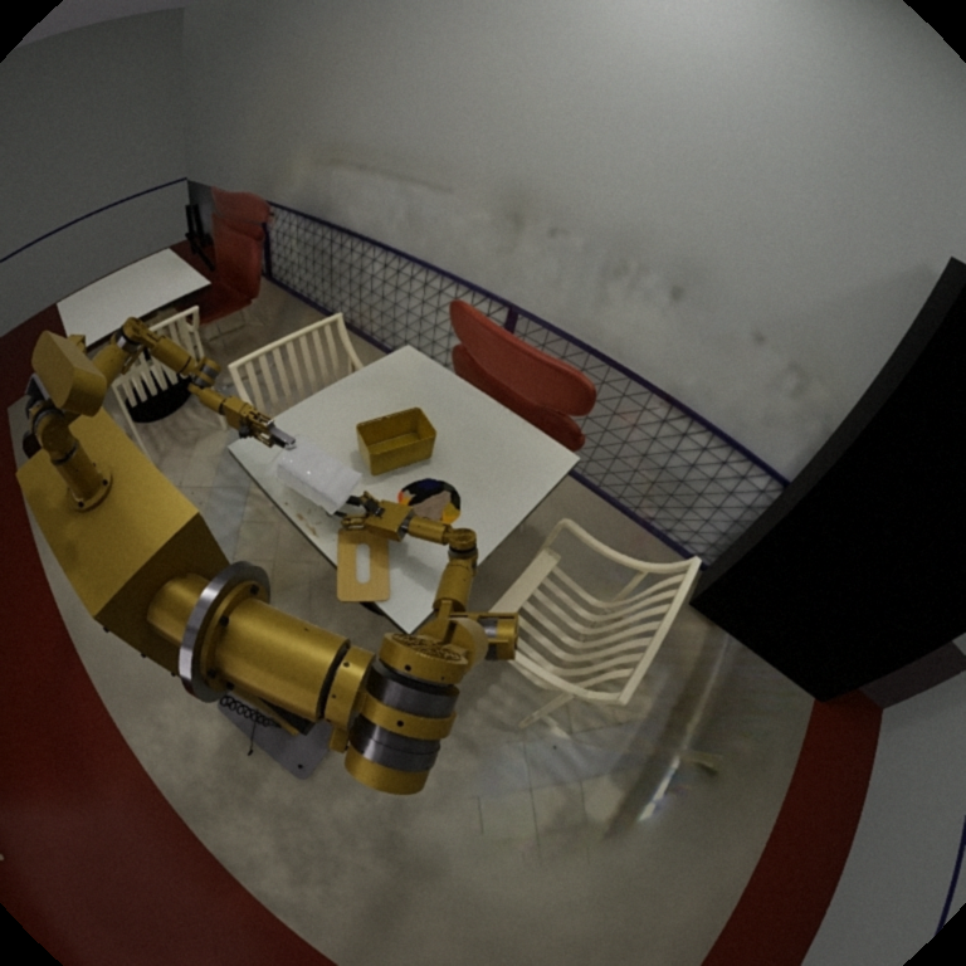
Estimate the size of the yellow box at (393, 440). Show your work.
Physical size: about 22.5 cm
Edge pixels: (359, 452), (433, 427)
Size in the image = sqrt((433 - 359)^2 + (452 - 427)^2) = 78 px
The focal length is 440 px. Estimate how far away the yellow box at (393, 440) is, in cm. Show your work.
Distance = focal length * physical size / size in the image = 440 * 22.5 / 78 = 126.9 cm
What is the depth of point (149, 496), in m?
0.40
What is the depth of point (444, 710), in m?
0.40
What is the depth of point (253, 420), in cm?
99.4
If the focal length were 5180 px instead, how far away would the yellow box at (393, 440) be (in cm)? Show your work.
Distance = focal length * physical size / size in the image = 5180 * 22.5 / 78 = 1494.2 cm
